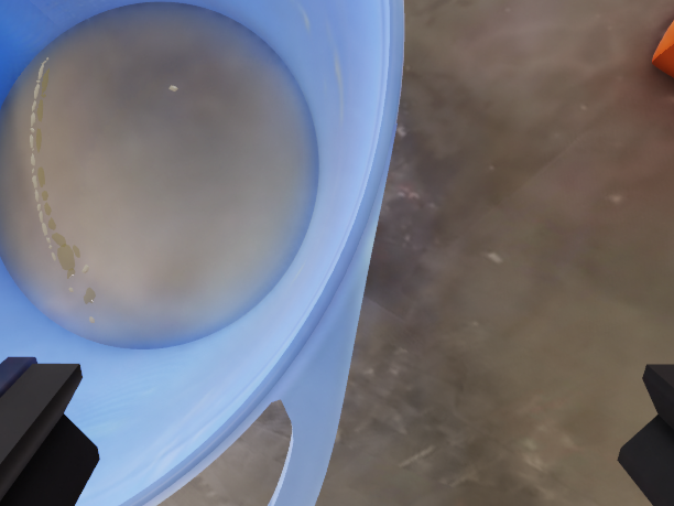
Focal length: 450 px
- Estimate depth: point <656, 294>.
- 287 mm
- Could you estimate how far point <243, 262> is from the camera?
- 281 mm
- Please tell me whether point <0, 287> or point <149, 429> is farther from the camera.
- point <0, 287>
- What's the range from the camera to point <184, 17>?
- 287 mm
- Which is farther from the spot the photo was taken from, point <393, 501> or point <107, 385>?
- point <393, 501>
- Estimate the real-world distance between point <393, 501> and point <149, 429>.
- 187 mm
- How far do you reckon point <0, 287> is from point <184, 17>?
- 214 mm
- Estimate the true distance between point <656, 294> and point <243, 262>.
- 255 mm
